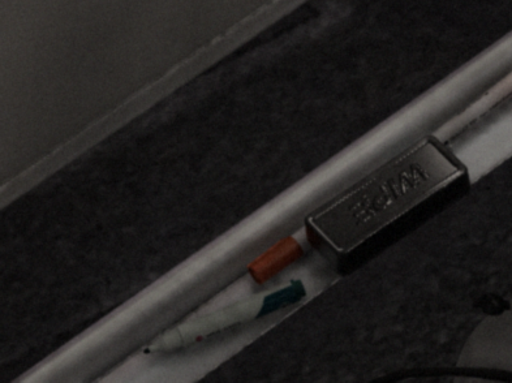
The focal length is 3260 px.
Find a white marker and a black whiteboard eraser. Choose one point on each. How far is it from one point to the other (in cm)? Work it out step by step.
White marker: at (482, 110), depth ~ 257.0 cm
Black whiteboard eraser: at (391, 185), depth ~ 249.4 cm
Offset in the image plane ~ 9.2 cm
Depth offset = 257.0 - 249.4 = 7.6 cm
Total distance = sqrt(offset in the image plane**2 + depth offset**2) = sqrt(9.2**2 + 7.6**2) = 11.9 cm
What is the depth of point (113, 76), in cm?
231.6
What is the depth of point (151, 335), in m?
2.490
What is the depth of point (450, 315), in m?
3.483
